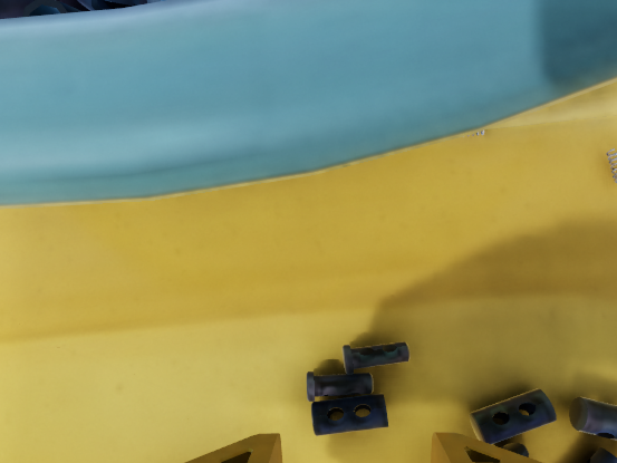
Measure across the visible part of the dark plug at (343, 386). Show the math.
Actual size ≈ 1.7 cm
Opposite edges: (307, 386), (373, 386)
Apparent size = 373 − 307 = 66 px
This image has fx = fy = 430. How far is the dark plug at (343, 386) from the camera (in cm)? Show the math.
Distance from the camera = focal length × actual size ÷ apparent size = 430 × 1.7 ÷ 66 = 11.1 cm
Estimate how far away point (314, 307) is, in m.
0.116
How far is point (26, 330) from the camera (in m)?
0.120
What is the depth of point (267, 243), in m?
0.121
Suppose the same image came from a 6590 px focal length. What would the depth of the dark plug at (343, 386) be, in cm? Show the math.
Distance from the camera = focal length × actual size ÷ apparent size = 6590 × 1.7 ÷ 66 = 169.7 cm
